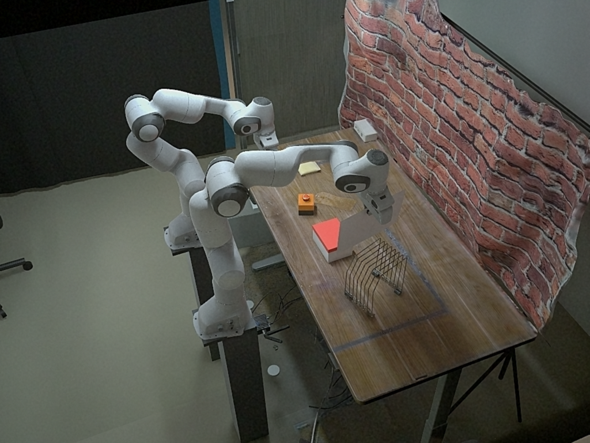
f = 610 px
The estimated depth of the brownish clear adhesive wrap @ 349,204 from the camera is two hundred eighty centimetres.
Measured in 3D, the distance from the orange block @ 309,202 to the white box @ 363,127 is sixty-six centimetres.
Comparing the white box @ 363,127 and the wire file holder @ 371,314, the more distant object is the white box.
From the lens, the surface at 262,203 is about two hundred eighty-two centimetres away.
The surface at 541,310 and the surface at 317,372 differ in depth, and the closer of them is the surface at 541,310.
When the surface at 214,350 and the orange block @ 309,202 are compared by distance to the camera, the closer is the orange block @ 309,202.
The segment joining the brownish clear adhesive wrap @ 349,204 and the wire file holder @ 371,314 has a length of sixty-five centimetres.
